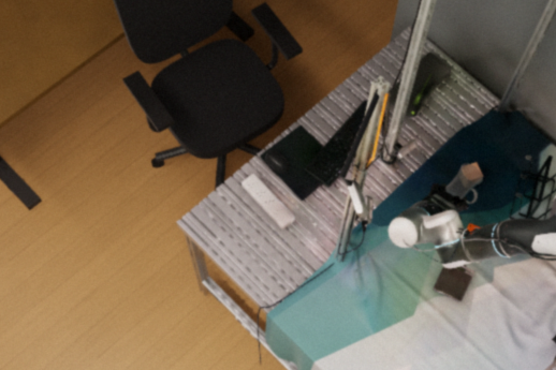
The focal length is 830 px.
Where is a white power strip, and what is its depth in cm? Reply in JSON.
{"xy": [260, 193], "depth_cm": 293.2}
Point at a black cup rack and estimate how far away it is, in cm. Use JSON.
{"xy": [530, 215], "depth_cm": 289.2}
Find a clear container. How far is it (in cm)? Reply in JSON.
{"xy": [463, 180], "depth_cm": 281.4}
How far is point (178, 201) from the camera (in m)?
3.76
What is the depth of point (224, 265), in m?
2.87
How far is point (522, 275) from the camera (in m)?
2.89
